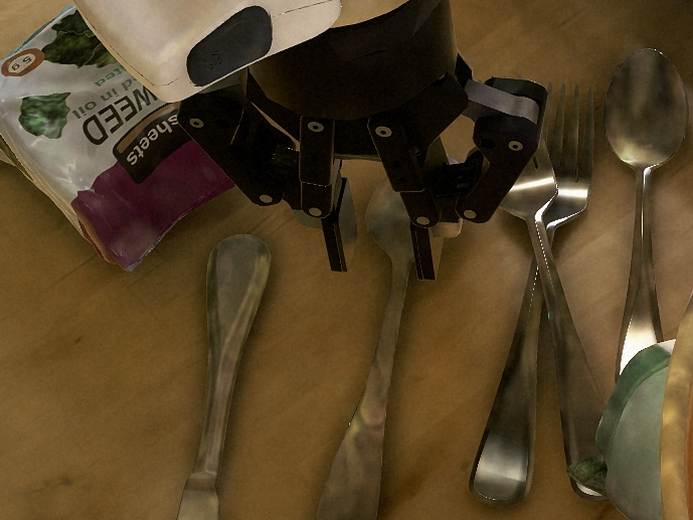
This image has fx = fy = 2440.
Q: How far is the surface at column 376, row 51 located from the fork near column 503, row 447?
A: About 0.191 m
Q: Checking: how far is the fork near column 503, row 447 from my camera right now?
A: About 0.936 m
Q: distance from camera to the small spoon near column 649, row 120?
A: About 1.023 m
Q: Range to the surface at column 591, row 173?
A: About 1.010 m
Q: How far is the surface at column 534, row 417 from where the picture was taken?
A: About 0.942 m
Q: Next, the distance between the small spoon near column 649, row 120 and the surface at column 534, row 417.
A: About 0.154 m
